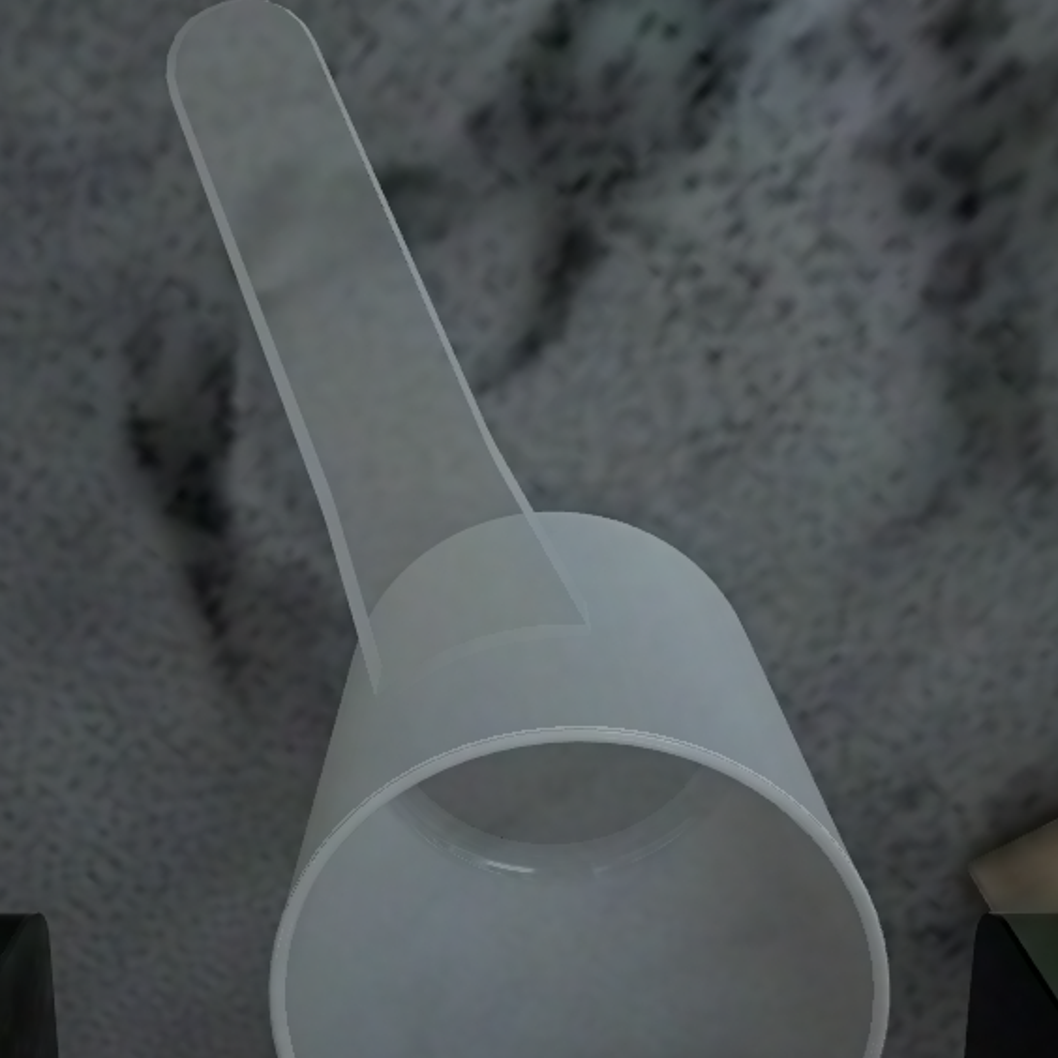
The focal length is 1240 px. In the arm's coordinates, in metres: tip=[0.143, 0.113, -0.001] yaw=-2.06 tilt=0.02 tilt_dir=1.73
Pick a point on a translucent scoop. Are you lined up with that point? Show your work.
Translucent scoop: at (539, 642)
Where the gripper would land: (509, 710)
Gap right in the image ≈ 0.002 m
Gap up in the image ≈ 0.024 m
Image right, in the arm's axes = (cos(yaw), sin(yaw)) = (cos(-2.06), sin(-2.06)) = (-0.470, -0.883)
Image up, in the arm's axes = (-sin(yaw), cos(yaw)) = (0.883, -0.470)
Move = gap right * image right + gap up * image up = 0.002 * (-0.470, -0.883) + 0.024 * (0.883, -0.470) = (0.020, -0.013) m
Goal = tip + move = (0.143, 0.113) + (0.020, -0.013) = (0.163, 0.100) m
Distance to move = sqrt(0.020^2 + (-0.013)^2) = 0.024 m
Lined up (within 0.02 m)? 0.024 >= 0.02, so no
